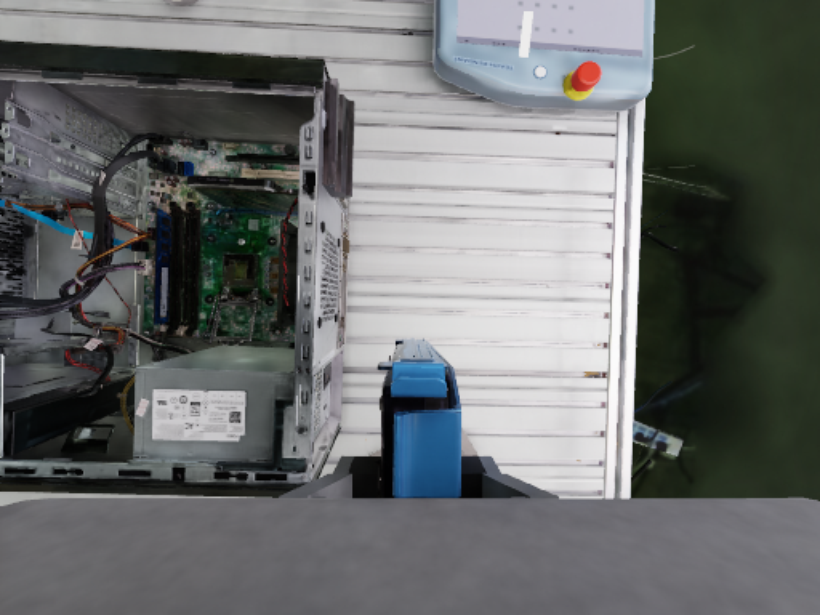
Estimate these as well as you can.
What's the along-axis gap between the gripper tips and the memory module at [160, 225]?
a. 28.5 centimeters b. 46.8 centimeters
a

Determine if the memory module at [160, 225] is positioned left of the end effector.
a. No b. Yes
b

